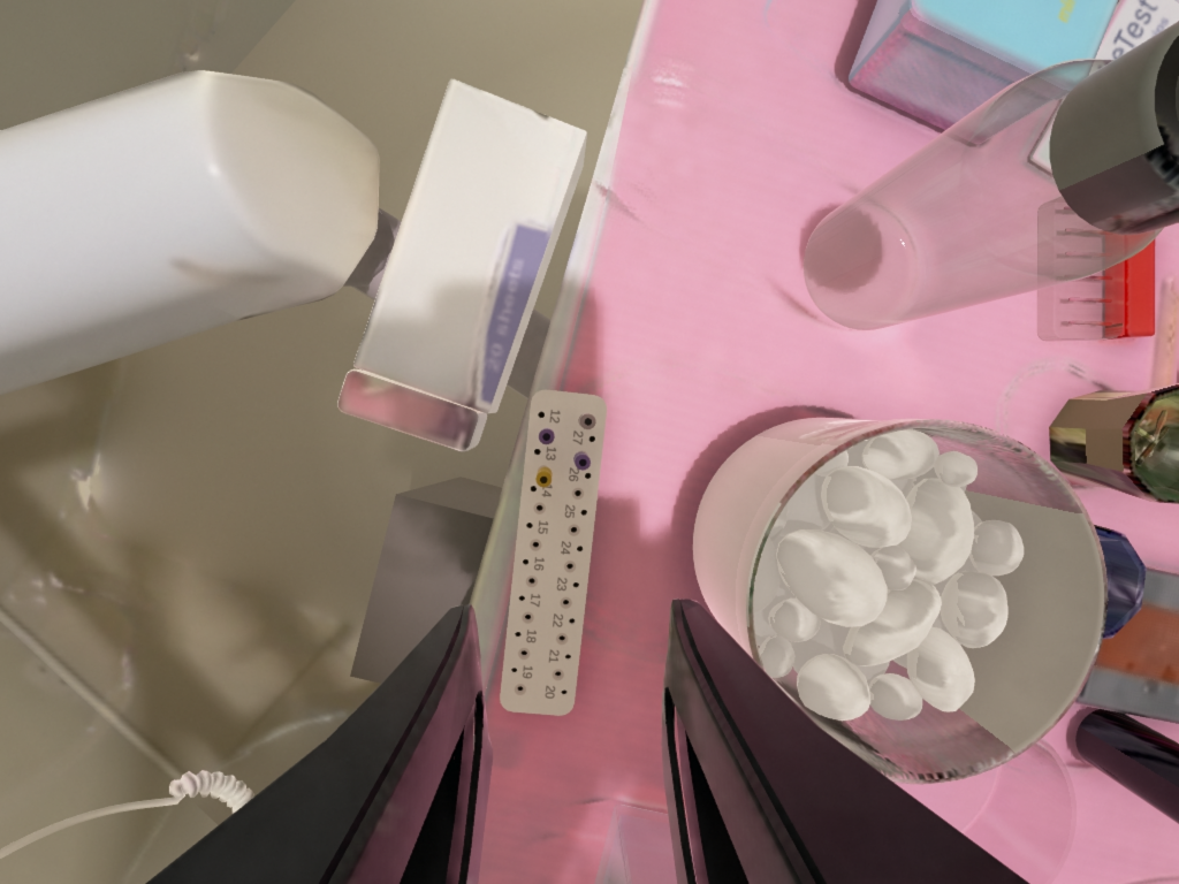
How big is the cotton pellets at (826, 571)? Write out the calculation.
Actual span ~ 2.5 cm
Opposite edges: (785, 535), (877, 615)
Span in the image = sqrt((877 - 785)**2 + (615 - 535)**2) = 122 px
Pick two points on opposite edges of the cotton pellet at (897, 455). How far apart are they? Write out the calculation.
Actual span ~ 1.7 cm
Opposite edges: (862, 461), (938, 449)
Span in the image = sqrt((938 - 862)**2 + (461 - 449)**2) = 77 px
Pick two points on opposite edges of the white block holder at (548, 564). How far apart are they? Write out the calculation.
Actual span ~ 8.0 cm
Opposite edges: (536, 713), (570, 392)
Span in the image = sqrt((570 - 536)**2 + (713 - 392)**2) = 323 px
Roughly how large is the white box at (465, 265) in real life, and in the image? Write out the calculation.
Actual span ~ 10.4 cm
Opposite edges: (407, 433), (522, 106)
Span in the image = sqrt((522 - 407)**2 + (433 - 106)**2) = 347 px
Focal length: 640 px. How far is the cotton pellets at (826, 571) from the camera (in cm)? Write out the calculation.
Depth = focal length * actual span / span in the image = 640 * 2.5 / 122 = 13.1 cm
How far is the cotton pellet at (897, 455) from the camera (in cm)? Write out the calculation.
Depth = focal length * actual span / span in the image = 640 * 1.7 / 77 = 14.1 cm
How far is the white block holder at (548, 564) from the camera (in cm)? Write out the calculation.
Depth = focal length * actual span / span in the image = 640 * 8.0 / 323 = 15.9 cm
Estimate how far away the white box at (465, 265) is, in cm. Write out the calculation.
Depth = focal length * actual span / span in the image = 640 * 10.4 / 347 = 19.2 cm
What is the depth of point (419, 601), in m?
0.845
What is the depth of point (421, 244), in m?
0.190
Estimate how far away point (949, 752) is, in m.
0.139
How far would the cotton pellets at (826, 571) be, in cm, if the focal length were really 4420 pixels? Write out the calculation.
Depth = focal length * actual span / span in the image = 4420 * 2.5 / 122 = 90.6 cm
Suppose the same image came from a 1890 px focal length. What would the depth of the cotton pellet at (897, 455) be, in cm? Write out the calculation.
Depth = focal length * actual span / span in the image = 1890 * 1.7 / 77 = 41.7 cm
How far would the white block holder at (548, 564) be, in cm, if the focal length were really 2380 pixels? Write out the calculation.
Depth = focal length * actual span / span in the image = 2380 * 8.0 / 323 = 58.9 cm
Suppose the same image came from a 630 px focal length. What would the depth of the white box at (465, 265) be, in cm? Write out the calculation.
Depth = focal length * actual span / span in the image = 630 * 10.4 / 347 = 18.9 cm
